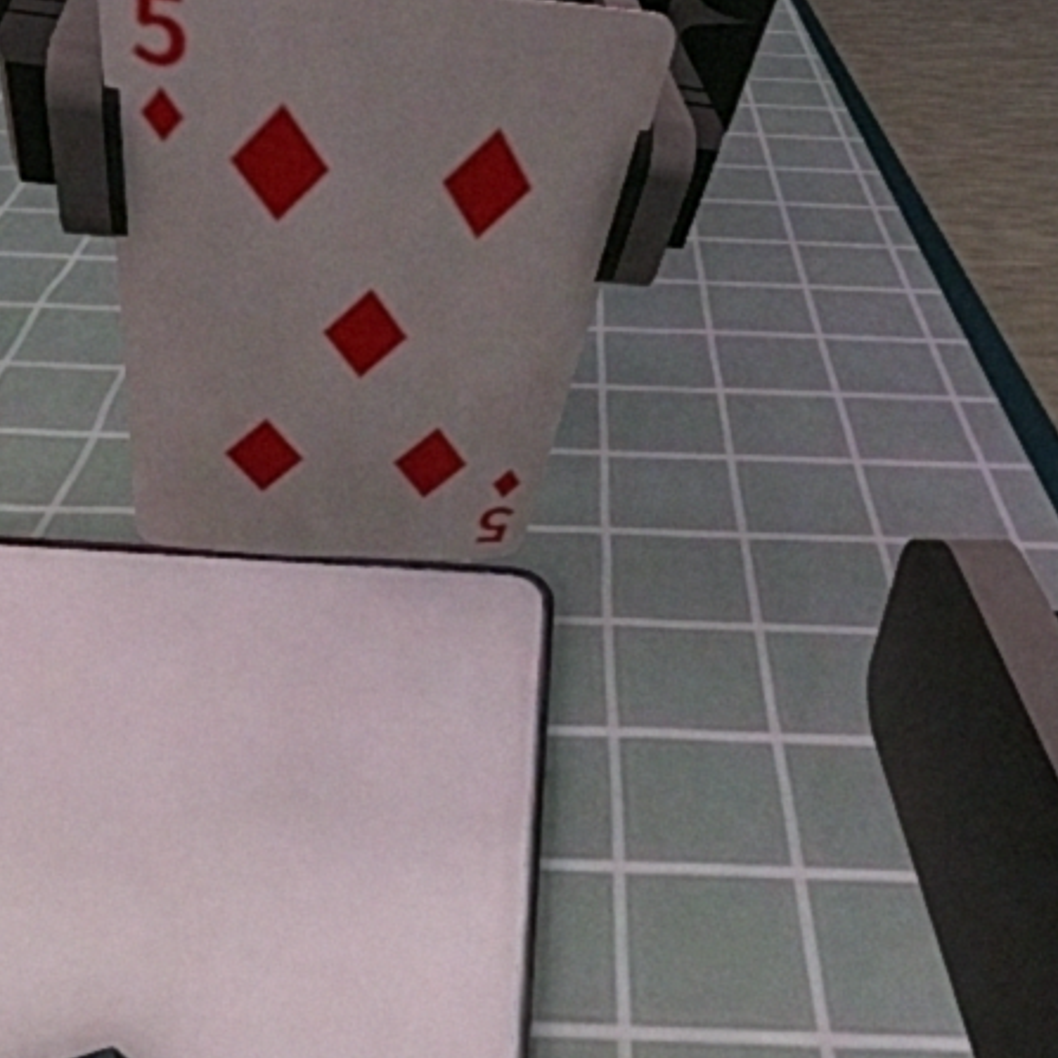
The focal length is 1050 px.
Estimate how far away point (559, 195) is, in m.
0.117
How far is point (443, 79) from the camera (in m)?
0.104
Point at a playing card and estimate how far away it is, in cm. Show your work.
Pixel: (384, 325)
Opposite edges: (116, 237), (593, 305)
Span in pixels = √((593 - 116)² + (305 - 237)²) = 482 px
True span ≈ 5.5 cm
Depth = focal length · true span / span in pixels = 1050 · 5.5 / 482 = 12.0 cm
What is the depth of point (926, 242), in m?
0.507
